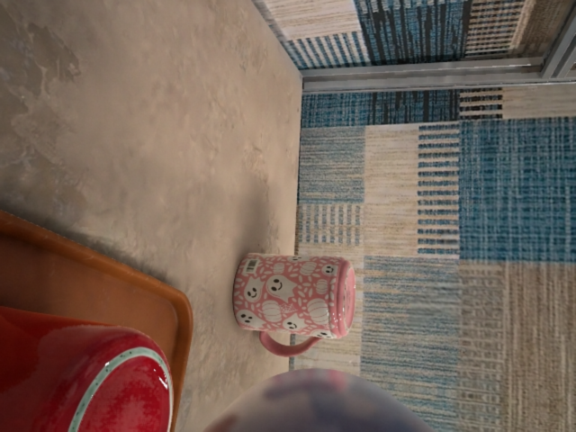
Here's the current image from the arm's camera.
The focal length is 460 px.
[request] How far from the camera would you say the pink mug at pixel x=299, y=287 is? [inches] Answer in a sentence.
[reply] The depth of the pink mug at pixel x=299, y=287 is 18.3 in.
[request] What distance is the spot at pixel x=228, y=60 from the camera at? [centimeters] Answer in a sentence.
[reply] The z-distance from the camera to the spot at pixel x=228, y=60 is 47.1 cm.
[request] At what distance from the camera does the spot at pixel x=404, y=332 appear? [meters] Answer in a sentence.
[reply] The estimated depth of the spot at pixel x=404, y=332 from the camera is 0.692 m.
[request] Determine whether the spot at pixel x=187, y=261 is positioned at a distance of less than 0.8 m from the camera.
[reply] Yes.
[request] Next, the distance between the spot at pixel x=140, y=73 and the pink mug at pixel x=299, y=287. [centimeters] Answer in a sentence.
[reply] The spot at pixel x=140, y=73 and the pink mug at pixel x=299, y=287 are 25.2 cm apart.
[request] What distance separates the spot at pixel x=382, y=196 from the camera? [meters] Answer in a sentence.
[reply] The distance from the camera to the spot at pixel x=382, y=196 is 0.728 m.
